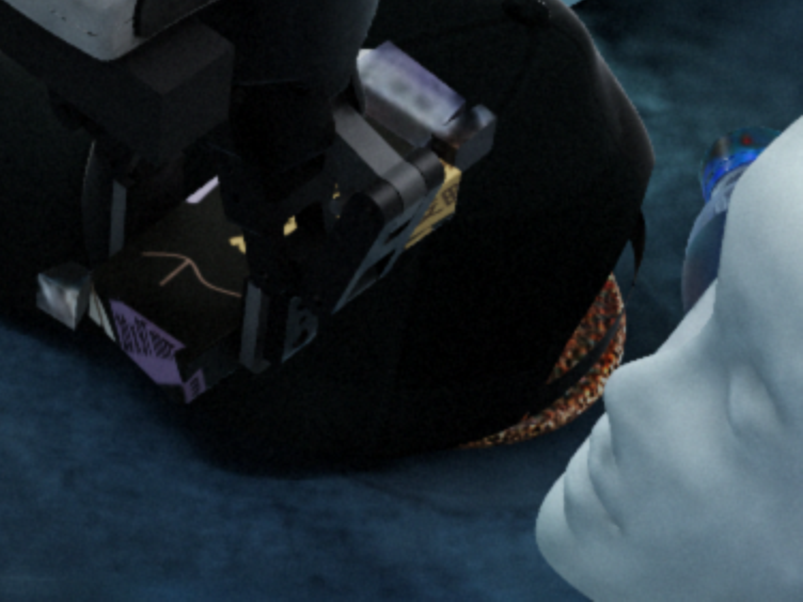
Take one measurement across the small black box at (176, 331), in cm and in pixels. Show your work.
Actual size: about 4.8 cm
Edge pixels: (128, 243), (207, 388)
Apparent size = sqrt((207 - 128)^2 + (388 - 243)^2) = 165 px
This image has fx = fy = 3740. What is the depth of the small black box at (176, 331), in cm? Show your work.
Depth = focal length * actual size / apparent size = 3740 * 4.8 / 165 = 108.8 cm
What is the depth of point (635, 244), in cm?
131.6
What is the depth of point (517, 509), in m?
1.249
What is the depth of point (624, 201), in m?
1.238
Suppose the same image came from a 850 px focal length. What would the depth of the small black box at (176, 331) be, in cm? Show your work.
Depth = focal length * actual size / apparent size = 850 * 4.8 / 165 = 24.7 cm
